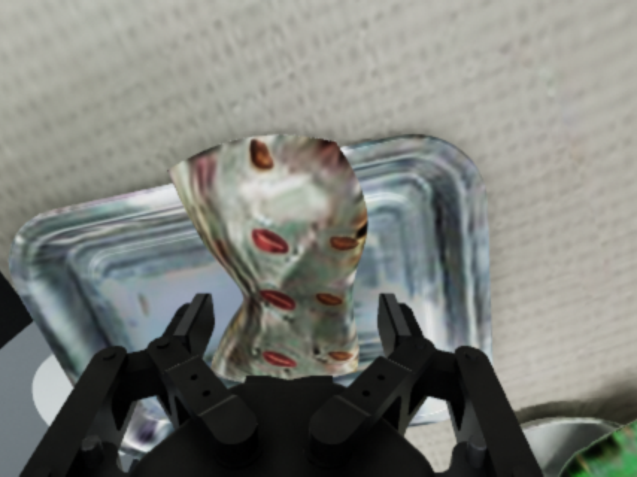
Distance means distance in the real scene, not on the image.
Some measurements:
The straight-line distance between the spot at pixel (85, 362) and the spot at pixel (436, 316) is 22.9 centimetres.
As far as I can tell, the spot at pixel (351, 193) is 17.0 centimetres from the camera.
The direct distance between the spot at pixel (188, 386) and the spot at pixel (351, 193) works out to 10.4 centimetres.
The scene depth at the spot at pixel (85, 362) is 23.5 centimetres.
